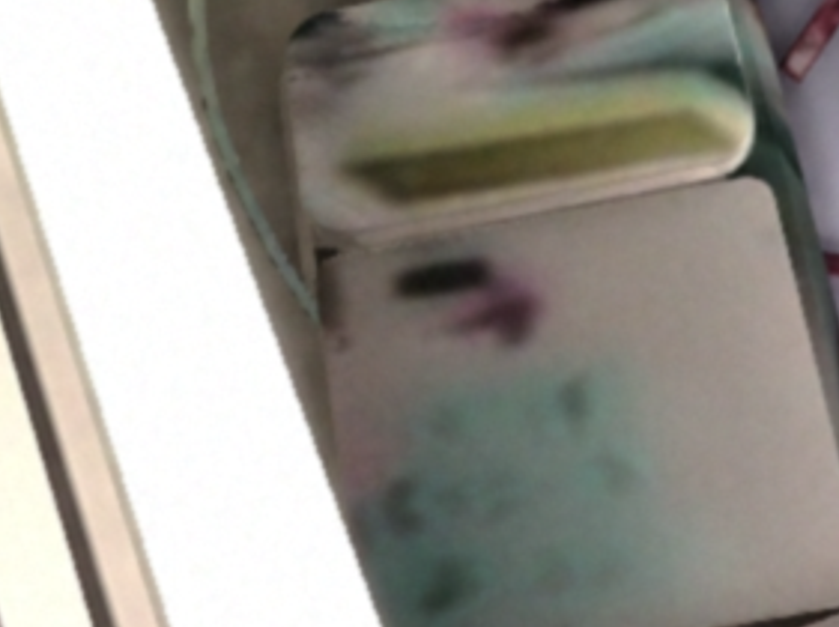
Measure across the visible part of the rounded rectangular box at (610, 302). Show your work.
Real size ≈ 12.2 cm
Edge pixels: (313, 354), (823, 265)
Apparent size = √((823 - 313)² + (354 - 265)²) = 518 px
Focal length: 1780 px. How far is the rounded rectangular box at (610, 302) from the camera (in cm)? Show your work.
Distance = focal length · real size / apparent size = 1780 · 12.2 / 518 = 41.9 cm
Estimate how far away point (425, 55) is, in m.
0.443
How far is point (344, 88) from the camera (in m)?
0.442
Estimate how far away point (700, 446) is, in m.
0.399
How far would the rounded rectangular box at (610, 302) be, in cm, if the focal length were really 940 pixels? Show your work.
Distance = focal length · real size / apparent size = 940 · 12.2 / 518 = 22.1 cm
